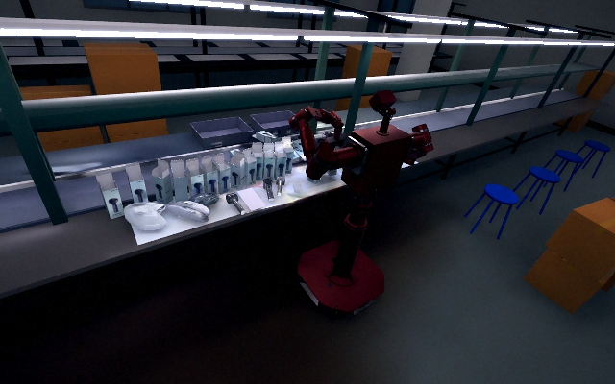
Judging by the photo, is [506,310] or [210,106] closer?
[210,106]

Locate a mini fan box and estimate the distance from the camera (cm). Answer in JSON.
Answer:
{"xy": [279, 169], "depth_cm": 209.9}

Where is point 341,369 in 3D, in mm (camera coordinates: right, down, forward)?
(209, 1087, 1908)

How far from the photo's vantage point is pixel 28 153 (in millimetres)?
1332

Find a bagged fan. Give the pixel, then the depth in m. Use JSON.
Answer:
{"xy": [186, 211], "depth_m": 1.684}

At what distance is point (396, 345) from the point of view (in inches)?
81.98

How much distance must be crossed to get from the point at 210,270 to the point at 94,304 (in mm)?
741

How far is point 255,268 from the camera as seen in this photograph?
2446 mm

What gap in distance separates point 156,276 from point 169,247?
0.297m

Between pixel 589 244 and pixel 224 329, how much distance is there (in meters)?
2.665

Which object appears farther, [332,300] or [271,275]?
[271,275]

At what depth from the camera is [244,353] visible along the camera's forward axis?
1.906 meters

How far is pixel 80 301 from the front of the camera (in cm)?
203.5

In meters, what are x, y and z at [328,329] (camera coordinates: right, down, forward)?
(0.140, 0.933, 2.107)

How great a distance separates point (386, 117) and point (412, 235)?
1.791m

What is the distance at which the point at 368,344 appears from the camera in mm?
2062

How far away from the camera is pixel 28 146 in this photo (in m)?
1.319

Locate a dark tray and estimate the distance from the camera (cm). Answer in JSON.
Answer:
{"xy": [212, 131], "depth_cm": 260.0}

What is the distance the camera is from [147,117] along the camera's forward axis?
62.11 inches

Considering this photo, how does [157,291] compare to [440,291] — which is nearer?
[157,291]
